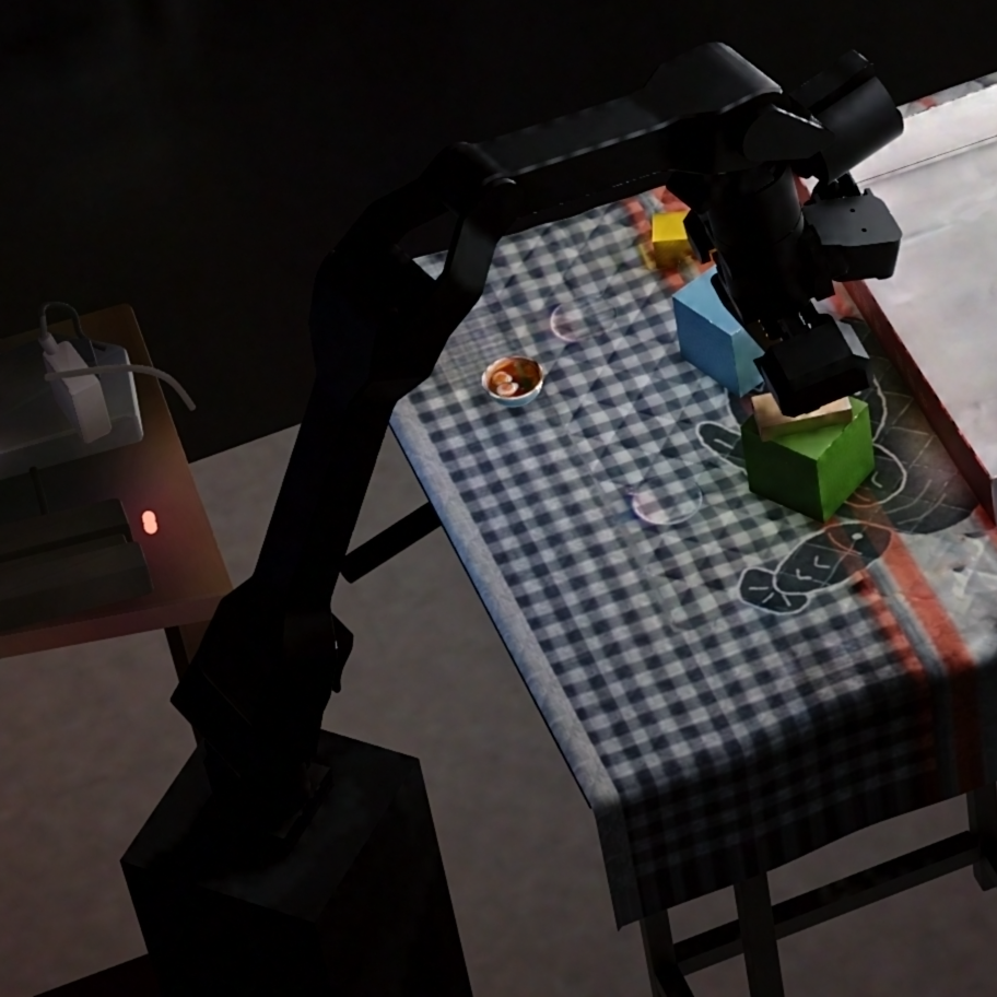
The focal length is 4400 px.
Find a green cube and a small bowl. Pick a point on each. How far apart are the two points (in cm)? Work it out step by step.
Green cube: pixel (799, 481), depth ≈ 286.0 cm
Small bowl: pixel (516, 386), depth ≈ 298.0 cm
Gap across the image ≈ 19.6 cm
Depth gap = 298.0 - 286.0 = 12.0 cm
Straight-line distance = √(gap across the image² + depth gap²) = √(19.6² + 12.0²) = 23.0 cm
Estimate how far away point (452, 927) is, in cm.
289.3
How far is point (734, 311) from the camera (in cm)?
281.6
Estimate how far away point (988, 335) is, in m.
2.973
